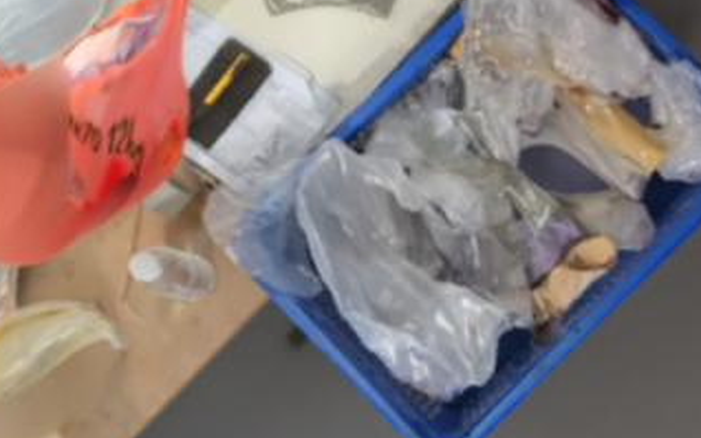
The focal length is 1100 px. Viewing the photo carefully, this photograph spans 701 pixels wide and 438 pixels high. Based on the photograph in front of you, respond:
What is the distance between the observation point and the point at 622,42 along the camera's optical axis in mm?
1403

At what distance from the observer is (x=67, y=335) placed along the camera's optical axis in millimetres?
1354

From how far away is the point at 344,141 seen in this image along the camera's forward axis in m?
1.450

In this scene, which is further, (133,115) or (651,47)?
(651,47)

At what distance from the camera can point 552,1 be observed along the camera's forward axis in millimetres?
1382

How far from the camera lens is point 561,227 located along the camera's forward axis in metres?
1.426

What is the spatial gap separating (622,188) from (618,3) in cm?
24.6

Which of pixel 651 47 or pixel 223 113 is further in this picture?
pixel 223 113

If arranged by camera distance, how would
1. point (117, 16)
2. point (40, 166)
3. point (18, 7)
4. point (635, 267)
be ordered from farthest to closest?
point (18, 7) > point (635, 267) > point (117, 16) > point (40, 166)

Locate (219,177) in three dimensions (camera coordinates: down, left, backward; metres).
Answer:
(-0.057, 0.177, -1.501)

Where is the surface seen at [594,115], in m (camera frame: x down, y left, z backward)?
(-0.134, -0.315, -1.413)

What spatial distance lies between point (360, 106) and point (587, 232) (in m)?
0.340

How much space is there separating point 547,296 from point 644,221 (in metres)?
0.163

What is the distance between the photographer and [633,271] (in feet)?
4.490

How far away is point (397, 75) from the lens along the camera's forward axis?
1.442m

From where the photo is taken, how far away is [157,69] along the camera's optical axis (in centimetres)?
97.6

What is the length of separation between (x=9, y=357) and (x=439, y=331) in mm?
525
